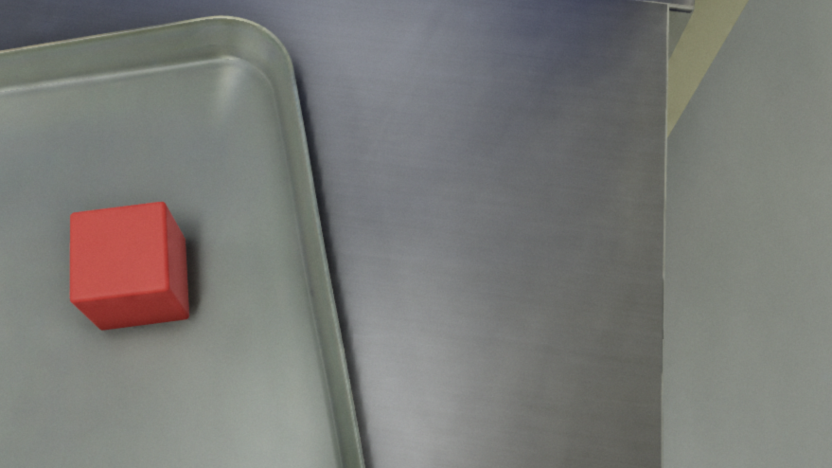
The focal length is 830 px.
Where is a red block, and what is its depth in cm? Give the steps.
Location: (123, 244)
Opposite edges: (119, 206), (134, 325)
Apparent size = √((134 − 119)² + (325 − 206)²) = 120 px
Actual size ≈ 4.9 cm
Distance from the camera = focal length × actual size / apparent size = 830 × 4.9 / 120 = 33.9 cm
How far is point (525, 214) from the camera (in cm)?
36.1
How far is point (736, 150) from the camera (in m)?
1.26
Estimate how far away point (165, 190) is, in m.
0.37
